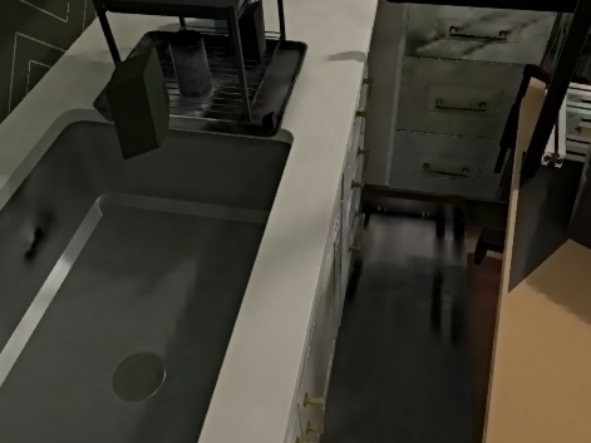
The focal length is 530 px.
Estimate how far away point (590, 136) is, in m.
1.204
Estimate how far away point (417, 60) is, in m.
1.538
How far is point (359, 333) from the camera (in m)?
1.674
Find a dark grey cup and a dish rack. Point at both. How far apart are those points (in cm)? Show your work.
Dark grey cup: at (191, 78), depth ~ 91.2 cm
Dish rack: at (251, 93), depth ~ 100.3 cm
Difference across the image ~ 9.3 cm
Depth difference = 100.3 - 91.2 = 9.1 cm
Straight-line distance = sqrt(difference across the image**2 + depth difference**2) = sqrt(9.3**2 + 9.1**2) = 13.0 cm
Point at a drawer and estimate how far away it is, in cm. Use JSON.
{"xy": [427, 168], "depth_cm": 181.0}
